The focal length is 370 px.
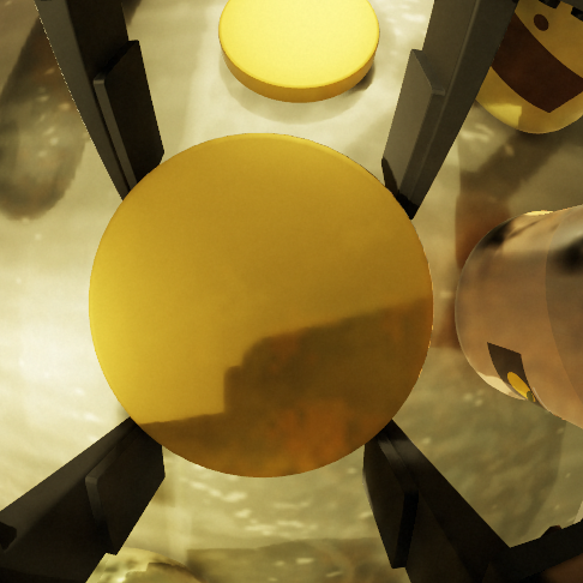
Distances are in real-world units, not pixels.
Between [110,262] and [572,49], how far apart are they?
18.9 centimetres

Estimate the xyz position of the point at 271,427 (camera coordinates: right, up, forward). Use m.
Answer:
(-0.005, -0.034, 0.089)

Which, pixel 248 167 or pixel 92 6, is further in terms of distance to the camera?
pixel 248 167

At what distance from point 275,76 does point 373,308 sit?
0.457ft

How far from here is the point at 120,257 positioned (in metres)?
0.088

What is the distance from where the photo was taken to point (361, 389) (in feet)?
0.292

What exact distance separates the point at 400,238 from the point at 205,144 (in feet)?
0.177

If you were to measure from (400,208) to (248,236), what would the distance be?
3.8 cm

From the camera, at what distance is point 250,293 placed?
8.8 cm

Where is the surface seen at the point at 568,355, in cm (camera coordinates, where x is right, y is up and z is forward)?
(8.7, -2.2, 9.4)

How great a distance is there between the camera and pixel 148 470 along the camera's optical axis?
0.090 meters

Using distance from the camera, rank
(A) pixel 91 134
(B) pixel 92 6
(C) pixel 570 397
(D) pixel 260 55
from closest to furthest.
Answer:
(B) pixel 92 6
(A) pixel 91 134
(C) pixel 570 397
(D) pixel 260 55

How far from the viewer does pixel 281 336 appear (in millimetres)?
88

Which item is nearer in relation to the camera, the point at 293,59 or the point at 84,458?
the point at 84,458

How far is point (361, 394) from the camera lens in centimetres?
8.9

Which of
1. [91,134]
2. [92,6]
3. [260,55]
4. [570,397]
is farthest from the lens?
[260,55]

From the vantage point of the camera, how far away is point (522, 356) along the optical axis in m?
0.123

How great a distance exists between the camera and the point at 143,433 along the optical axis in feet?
0.294

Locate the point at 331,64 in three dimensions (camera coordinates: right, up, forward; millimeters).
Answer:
(21, 116, 164)

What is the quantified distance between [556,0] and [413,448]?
97 millimetres

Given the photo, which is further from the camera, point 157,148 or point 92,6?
point 157,148

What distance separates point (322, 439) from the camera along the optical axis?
0.090m
